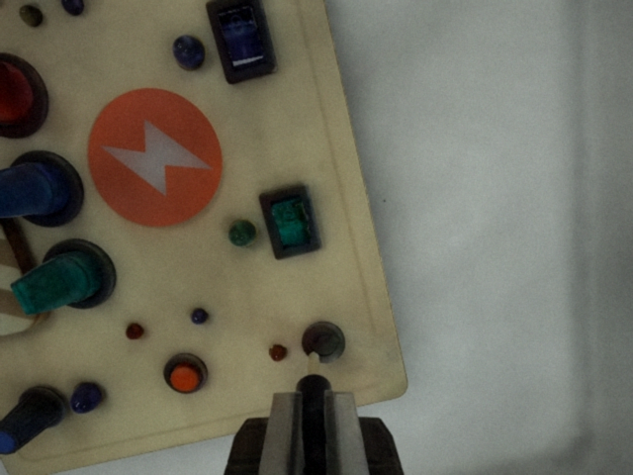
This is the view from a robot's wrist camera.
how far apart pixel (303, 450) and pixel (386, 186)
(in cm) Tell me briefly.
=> I get 9.8 centimeters.
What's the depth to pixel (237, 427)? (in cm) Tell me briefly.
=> Pixel (237, 427) sits about 12.7 centimeters away.
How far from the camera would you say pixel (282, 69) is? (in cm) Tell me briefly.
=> That's 10.3 centimeters.
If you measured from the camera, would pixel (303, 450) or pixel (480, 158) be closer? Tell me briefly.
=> I'd say pixel (303, 450).
